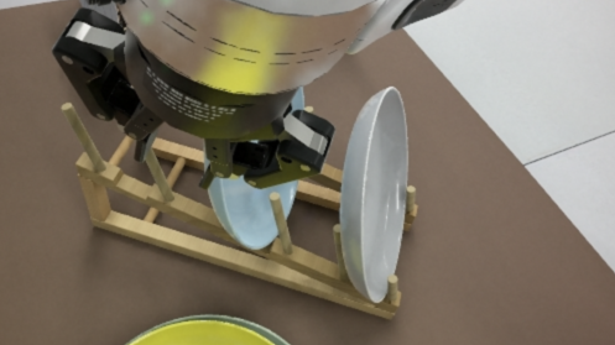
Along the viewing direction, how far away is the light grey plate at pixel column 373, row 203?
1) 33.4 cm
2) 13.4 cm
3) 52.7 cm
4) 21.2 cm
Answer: 3)
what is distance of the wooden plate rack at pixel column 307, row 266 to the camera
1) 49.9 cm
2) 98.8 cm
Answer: 1)
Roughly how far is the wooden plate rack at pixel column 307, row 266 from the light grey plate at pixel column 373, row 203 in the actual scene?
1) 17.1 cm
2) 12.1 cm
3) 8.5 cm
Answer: 3)
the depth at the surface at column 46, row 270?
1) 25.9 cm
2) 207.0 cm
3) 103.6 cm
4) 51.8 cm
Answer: 4)
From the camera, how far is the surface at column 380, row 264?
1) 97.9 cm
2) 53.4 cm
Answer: 2)
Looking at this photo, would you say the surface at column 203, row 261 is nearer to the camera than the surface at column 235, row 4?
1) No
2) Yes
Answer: 1)
